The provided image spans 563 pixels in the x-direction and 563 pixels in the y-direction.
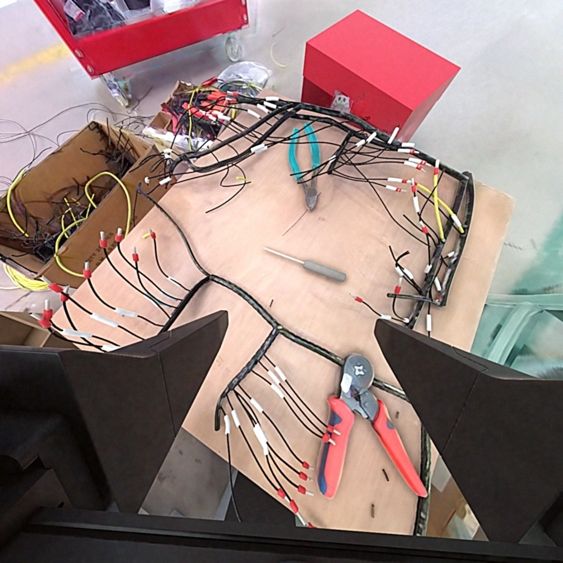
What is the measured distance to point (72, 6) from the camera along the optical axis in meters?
0.62

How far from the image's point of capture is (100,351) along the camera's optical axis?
276 mm

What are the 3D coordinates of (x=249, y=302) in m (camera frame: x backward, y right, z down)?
(-0.284, -0.051, 0.034)

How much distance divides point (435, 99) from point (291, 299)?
0.72 metres

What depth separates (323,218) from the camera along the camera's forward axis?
34.1 cm

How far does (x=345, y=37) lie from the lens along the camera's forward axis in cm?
49.8

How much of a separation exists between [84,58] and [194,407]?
1.24m

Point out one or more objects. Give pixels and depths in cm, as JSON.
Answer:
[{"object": "black wire harness", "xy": [299, 341], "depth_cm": 26.7}]

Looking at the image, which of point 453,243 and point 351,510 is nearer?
point 351,510

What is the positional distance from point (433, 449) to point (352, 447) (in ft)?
0.38

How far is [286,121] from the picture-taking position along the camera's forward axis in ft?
1.32

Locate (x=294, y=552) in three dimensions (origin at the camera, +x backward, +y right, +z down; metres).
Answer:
(-0.029, 0.002, 0.044)

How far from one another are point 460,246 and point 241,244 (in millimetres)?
388

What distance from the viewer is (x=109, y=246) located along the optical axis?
17.81 inches

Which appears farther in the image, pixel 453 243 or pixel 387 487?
pixel 453 243

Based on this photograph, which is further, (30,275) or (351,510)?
(30,275)

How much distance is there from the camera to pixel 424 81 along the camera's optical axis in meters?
0.46

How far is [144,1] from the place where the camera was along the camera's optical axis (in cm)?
69.9
